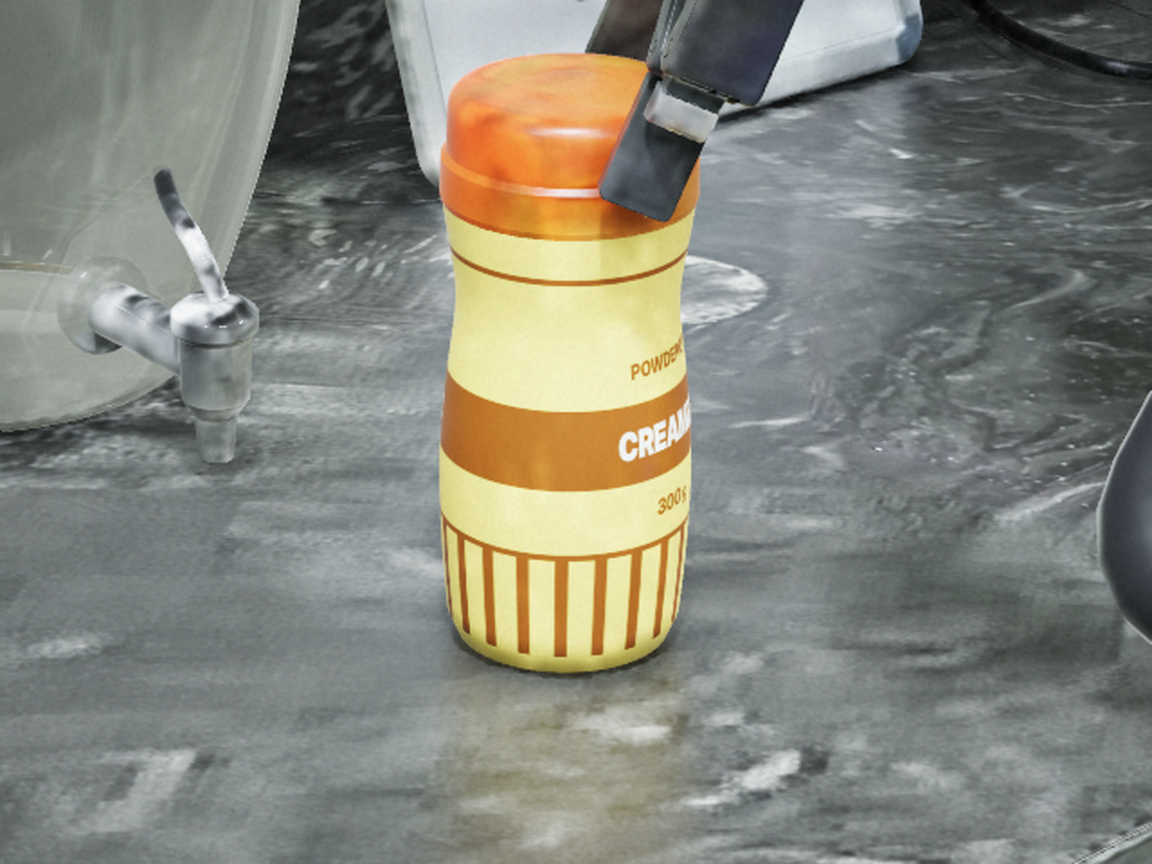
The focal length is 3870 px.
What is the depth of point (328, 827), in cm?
105.1
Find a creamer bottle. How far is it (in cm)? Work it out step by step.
Pixel: (535, 387)
Endpoints: (441, 438), (690, 441)
Span in pixels = √((690 - 441)² + (441 - 438)²) = 249 px
Real span ≈ 7.2 cm
Depth = focal length · real span / span in pixels = 3870 · 7.2 / 249 = 111.9 cm
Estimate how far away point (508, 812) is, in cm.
106.0
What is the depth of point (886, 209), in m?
1.500
